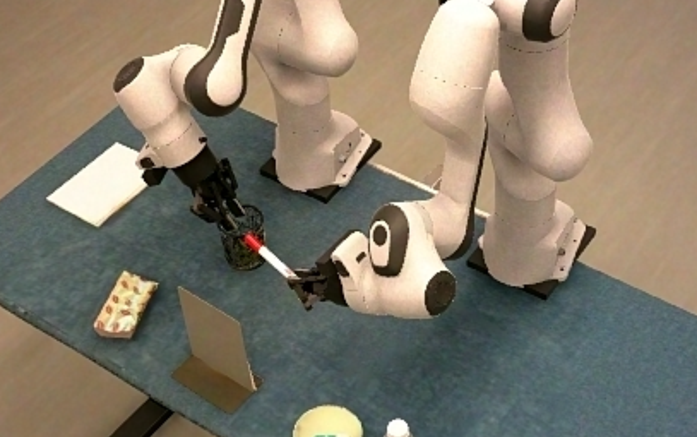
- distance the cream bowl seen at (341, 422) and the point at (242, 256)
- 0.43m
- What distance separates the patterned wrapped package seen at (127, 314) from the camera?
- 2.20m
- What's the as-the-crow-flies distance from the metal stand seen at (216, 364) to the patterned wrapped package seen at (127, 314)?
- 0.21m
